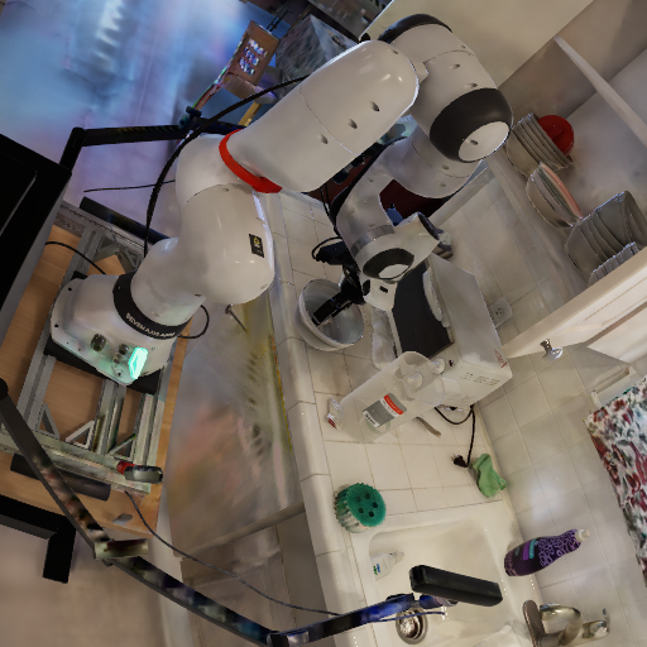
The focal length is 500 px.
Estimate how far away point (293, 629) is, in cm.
50.8
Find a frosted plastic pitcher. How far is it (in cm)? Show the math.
Location: (384, 408)
Edges: (343, 428), (436, 369)
Apparent size = √((436 − 343)² + (428 − 369)²) = 110 px
True size ≈ 23.3 cm
Depth = focal length × true size ÷ apparent size = 500 × 23.3 ÷ 110 = 105.9 cm
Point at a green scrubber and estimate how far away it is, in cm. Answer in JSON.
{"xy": [367, 512], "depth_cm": 88.6}
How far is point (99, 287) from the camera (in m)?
0.710
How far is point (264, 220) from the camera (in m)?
0.601
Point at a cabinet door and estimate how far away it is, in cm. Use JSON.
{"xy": [583, 327], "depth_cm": 75.7}
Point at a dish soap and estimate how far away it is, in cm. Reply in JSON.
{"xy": [521, 560], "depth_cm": 105.7}
